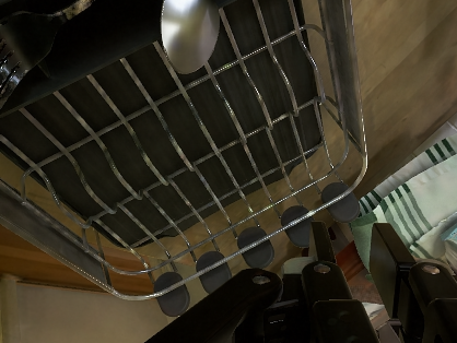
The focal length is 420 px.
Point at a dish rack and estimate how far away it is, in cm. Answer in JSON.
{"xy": [293, 219], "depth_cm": 53.3}
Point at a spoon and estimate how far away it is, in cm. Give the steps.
Location: (187, 39)
Endpoints: (161, 7), (217, 7)
Span in pixels = 217 - 161 = 56 px
Actual span ~ 3.2 cm
Distance = focal length * actual span / span in pixels = 420 * 3.2 / 56 = 24.0 cm
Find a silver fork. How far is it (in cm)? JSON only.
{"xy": [26, 47], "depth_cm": 22.7}
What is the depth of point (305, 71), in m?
0.46
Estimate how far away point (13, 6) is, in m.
0.25
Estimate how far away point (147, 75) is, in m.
0.38
